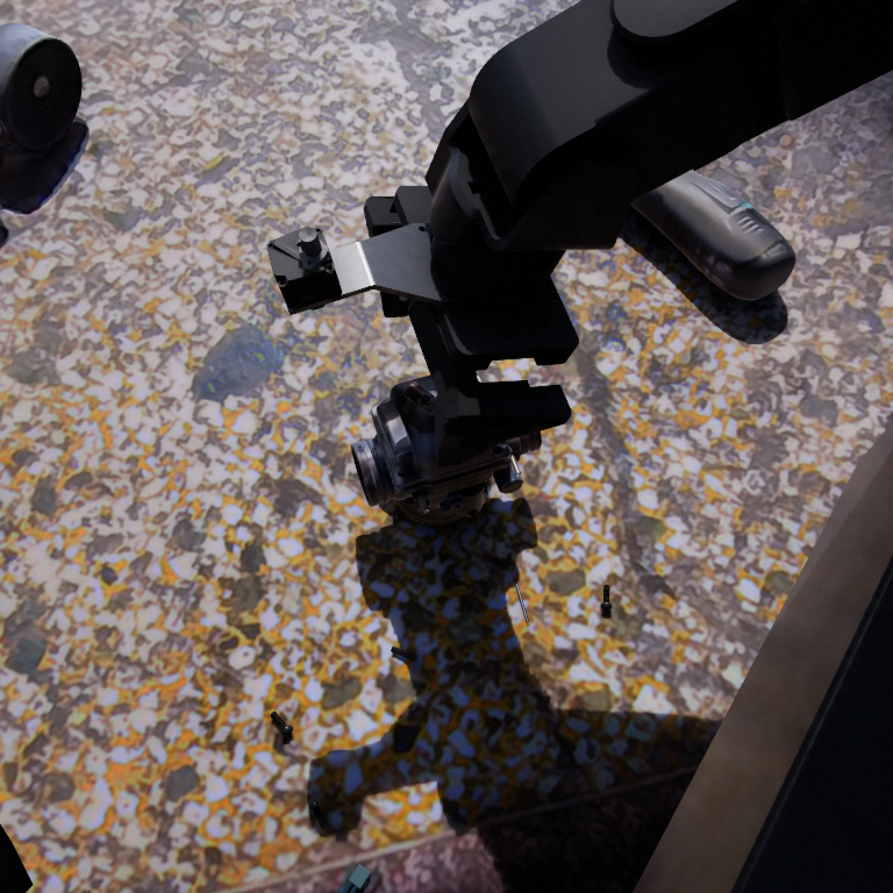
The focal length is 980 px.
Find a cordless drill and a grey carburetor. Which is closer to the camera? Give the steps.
Cordless drill: at (752, 258), depth ~ 67.1 cm
Grey carburetor: at (445, 495), depth ~ 57.2 cm
Depths: 57.2 < 67.1
Answer: grey carburetor
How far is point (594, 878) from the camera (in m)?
0.529
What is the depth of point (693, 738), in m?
0.565
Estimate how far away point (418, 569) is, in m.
0.611
